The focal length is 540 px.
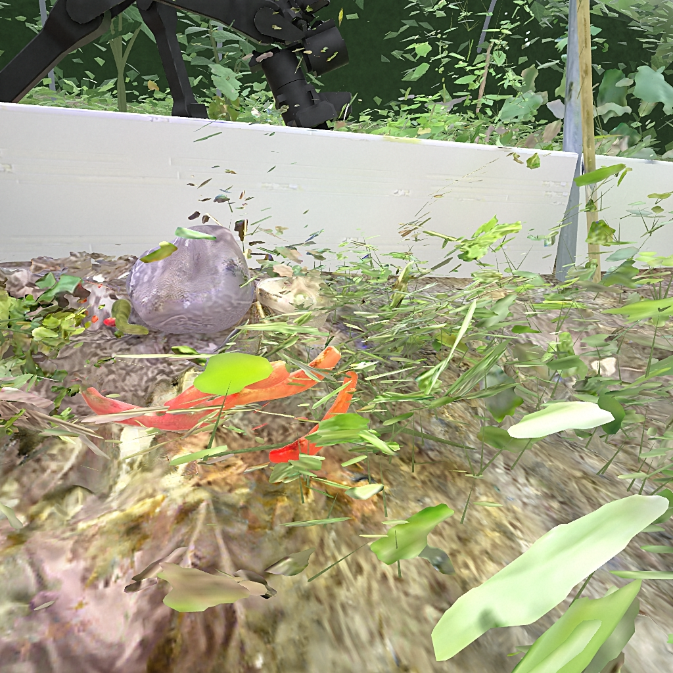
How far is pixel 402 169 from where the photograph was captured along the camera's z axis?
813mm

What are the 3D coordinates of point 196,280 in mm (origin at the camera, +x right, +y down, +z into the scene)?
(-150, -59, 581)

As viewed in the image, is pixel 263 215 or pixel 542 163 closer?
pixel 263 215

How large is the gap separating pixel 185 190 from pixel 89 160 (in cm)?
11.6

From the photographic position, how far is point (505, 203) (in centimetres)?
90.4

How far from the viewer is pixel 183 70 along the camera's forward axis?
1257 mm

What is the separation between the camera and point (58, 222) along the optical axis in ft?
2.183

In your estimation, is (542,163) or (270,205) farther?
(542,163)

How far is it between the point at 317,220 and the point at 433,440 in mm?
414

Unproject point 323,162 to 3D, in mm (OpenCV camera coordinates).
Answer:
(-19, -245, 763)

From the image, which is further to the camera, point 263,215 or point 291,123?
point 291,123

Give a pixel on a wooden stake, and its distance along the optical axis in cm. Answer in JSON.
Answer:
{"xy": [583, 10], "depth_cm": 86.2}

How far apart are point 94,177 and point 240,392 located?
378 millimetres

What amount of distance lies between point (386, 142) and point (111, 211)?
39.1 centimetres

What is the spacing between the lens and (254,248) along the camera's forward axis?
2.533 ft

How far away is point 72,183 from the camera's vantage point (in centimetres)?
65.6

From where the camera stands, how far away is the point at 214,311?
0.574m

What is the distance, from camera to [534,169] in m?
0.902
